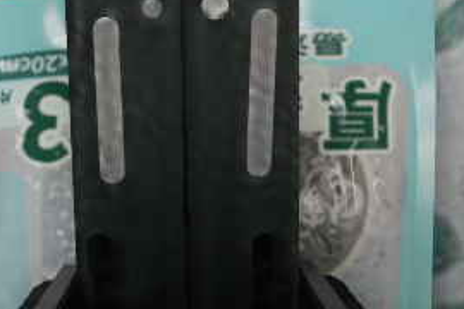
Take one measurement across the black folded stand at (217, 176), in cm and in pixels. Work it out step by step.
Real size ≈ 6.1 cm
Endpoints: (72, 179), (298, 175)
Size in the image = √((298 - 72)² + (179 - 175)²) = 226 px
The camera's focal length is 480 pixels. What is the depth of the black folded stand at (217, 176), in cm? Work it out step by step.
Depth = focal length · real size / size in the image = 480 · 6.1 / 226 = 13.0 cm
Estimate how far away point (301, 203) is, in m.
0.144
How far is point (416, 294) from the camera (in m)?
0.160
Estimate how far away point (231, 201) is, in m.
0.129
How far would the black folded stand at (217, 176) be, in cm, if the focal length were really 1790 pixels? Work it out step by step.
Depth = focal length · real size / size in the image = 1790 · 6.1 / 226 = 48.3 cm
